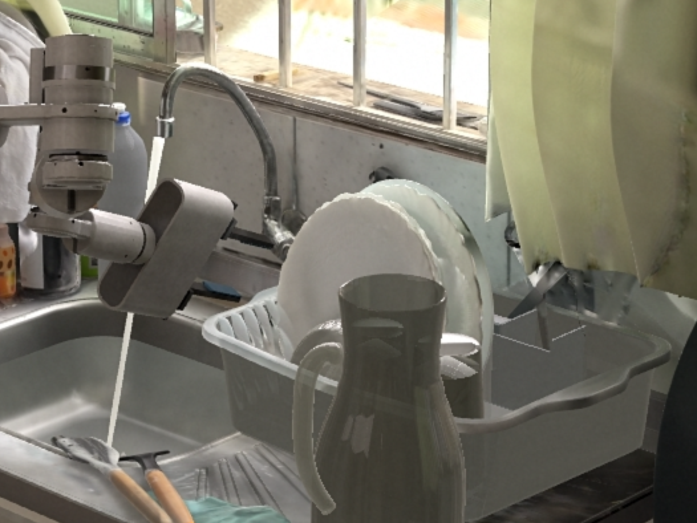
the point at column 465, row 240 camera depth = 2.78 m
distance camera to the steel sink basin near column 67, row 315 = 3.21 m
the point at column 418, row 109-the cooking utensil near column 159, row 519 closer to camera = The cooking utensil near column 159, row 519
